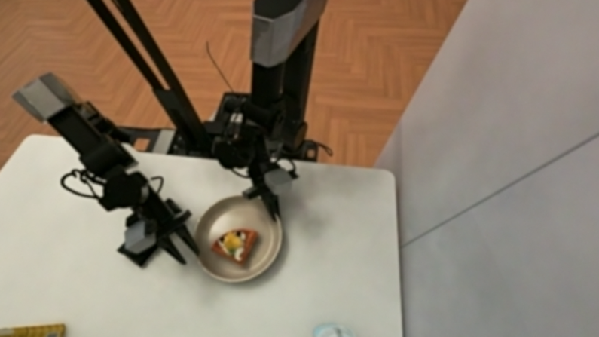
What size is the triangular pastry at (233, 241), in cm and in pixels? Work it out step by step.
Real span ~ 7.3 cm
Edge pixels: (226, 257), (240, 228)
Span in pixels = sqrt((240 - 226)**2 + (257 - 228)**2) = 32 px
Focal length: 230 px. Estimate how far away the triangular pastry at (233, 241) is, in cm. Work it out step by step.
Distance from the camera = focal length * real span / span in pixels = 230 * 7.3 / 32 = 52.5 cm
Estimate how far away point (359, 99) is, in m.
1.651
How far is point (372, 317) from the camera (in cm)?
47.2
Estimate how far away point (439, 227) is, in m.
0.399
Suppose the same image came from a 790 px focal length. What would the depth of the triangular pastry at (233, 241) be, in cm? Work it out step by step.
Distance from the camera = focal length * real span / span in pixels = 790 * 7.3 / 32 = 180.2 cm
